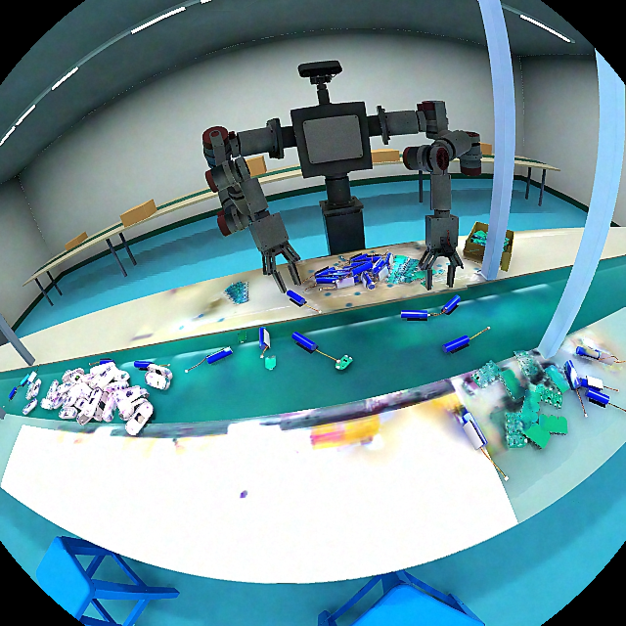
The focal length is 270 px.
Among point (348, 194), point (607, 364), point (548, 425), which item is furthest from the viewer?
point (348, 194)

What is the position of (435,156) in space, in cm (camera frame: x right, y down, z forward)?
(28.2, -36.1, 49.5)

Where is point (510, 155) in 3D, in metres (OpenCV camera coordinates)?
(0.492, -0.394, 0.454)

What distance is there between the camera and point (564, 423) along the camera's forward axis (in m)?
0.32

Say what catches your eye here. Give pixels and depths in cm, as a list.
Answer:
- pale blue post [499,211]: 55.6 cm

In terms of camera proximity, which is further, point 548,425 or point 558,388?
point 558,388

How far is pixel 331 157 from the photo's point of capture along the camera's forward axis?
2.883 feet

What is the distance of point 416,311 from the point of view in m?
0.63

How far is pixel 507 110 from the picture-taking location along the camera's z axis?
0.38 meters

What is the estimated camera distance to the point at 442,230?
0.59 meters

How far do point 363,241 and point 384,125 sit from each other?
1.643 feet

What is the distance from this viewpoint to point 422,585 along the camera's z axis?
461 mm

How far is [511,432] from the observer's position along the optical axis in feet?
1.16

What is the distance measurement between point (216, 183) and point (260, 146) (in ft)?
1.23

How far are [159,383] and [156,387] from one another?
0.01 metres

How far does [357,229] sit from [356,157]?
30.4 cm

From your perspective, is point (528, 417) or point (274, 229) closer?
point (528, 417)

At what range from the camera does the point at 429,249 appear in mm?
634
